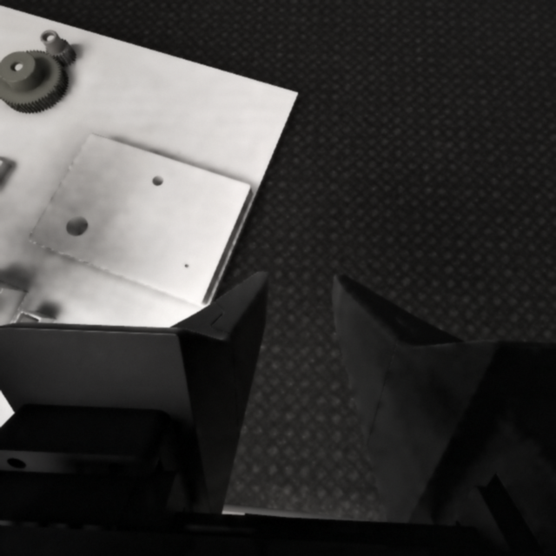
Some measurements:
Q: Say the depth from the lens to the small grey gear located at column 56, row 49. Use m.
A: 0.259 metres
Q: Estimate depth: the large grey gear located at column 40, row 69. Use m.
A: 0.253 metres
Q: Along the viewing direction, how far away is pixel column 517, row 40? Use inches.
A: 11.0 inches
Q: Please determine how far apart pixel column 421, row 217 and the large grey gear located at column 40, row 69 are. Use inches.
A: 14.5 inches
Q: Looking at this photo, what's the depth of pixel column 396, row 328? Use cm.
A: 6.4 centimetres
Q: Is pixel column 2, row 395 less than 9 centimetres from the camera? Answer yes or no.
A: no
